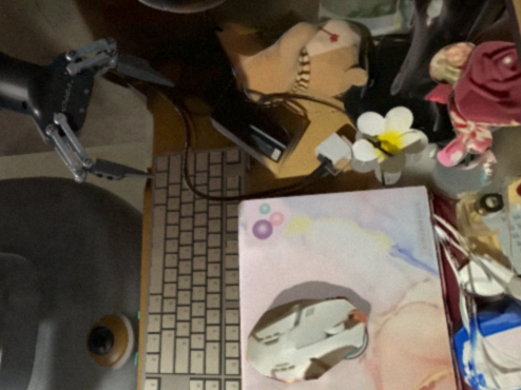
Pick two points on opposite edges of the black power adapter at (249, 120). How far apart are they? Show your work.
Real size ≈ 11.9 cm
Opposite edges: (218, 100), (292, 147)
Size in the image = √((292 − 218)² + (147 − 100)²) = 88 px
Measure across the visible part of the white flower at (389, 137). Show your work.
Real size ≈ 8.5 cm
Opposite edges: (374, 171), (403, 107)
Size in the image = √((403 − 374)² + (171 − 107)²) = 70 px
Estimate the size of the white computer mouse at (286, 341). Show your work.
Real size ≈ 12.0 cm
Opposite edges: (246, 345), (362, 335)
Size in the image = √((362 − 246)² + (345 − 335)²) = 116 px
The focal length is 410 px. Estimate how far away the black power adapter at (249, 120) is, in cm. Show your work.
Depth = focal length × real size / size in the image = 410 × 11.9 / 88 = 55.4 cm
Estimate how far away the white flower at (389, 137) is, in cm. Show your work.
Depth = focal length × real size / size in the image = 410 × 8.5 / 70 = 49.8 cm
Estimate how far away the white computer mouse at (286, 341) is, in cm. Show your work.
Depth = focal length × real size / size in the image = 410 × 12.0 / 116 = 42.4 cm
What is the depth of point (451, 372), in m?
0.42
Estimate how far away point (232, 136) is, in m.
0.56
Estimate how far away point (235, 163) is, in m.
0.56
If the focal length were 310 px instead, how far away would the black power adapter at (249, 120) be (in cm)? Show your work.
Depth = focal length × real size / size in the image = 310 × 11.9 / 88 = 41.9 cm
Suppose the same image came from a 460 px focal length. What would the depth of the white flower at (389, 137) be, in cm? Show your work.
Depth = focal length × real size / size in the image = 460 × 8.5 / 70 = 55.9 cm
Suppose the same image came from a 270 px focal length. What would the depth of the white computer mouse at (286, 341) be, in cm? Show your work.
Depth = focal length × real size / size in the image = 270 × 12.0 / 116 = 27.9 cm
